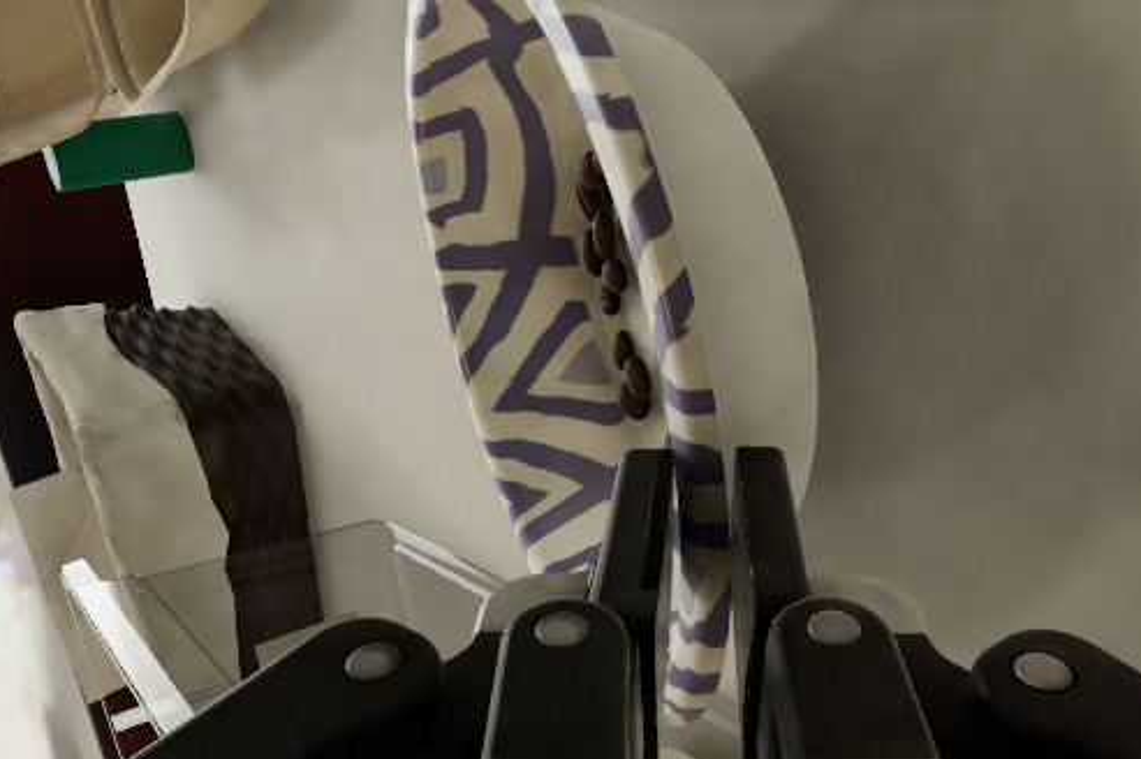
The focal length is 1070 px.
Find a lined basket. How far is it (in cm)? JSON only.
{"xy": [225, 477], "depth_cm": 49.4}
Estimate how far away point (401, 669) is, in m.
0.096
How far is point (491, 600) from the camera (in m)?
0.114
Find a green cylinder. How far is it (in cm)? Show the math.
Position in the image: (105, 142)
Edge pixels: (113, 118), (122, 182)
Span in the image = sqrt((122 - 113)**2 + (182 - 118)**2) = 65 px
Physical span ~ 2.9 cm
Distance from the camera = focal length * physical span / span in the image = 1070 * 2.9 / 65 = 47.7 cm
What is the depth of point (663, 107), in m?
0.151
